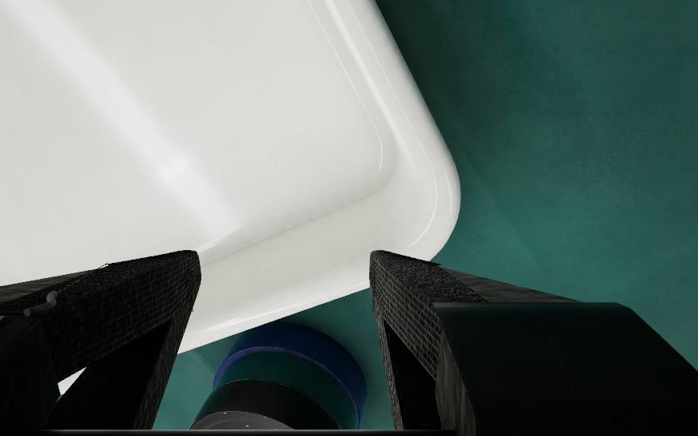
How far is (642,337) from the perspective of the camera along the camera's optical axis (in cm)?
7.2

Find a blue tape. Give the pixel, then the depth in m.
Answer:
(317, 343), 0.275 m

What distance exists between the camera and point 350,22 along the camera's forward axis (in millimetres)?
175

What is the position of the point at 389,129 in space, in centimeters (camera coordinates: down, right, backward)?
(-3.3, 1.5, -22.5)

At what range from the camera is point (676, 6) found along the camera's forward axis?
193 mm

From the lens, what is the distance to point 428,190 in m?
0.193

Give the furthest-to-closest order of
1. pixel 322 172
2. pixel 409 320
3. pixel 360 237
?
pixel 322 172
pixel 360 237
pixel 409 320

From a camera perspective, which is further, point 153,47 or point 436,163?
point 153,47

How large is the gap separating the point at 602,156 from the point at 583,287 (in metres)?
0.056

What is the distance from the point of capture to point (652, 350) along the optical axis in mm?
69

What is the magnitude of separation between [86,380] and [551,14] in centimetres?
17.8

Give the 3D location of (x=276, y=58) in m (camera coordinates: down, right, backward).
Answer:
(-0.061, -0.028, -0.226)

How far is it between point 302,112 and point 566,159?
101 mm

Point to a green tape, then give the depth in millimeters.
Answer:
(286, 368), 259 millimeters

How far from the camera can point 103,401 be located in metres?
0.114

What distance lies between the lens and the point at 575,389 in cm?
6.2

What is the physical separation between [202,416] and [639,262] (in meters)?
0.185

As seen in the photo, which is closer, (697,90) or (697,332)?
(697,90)

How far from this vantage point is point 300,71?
22.6 centimetres
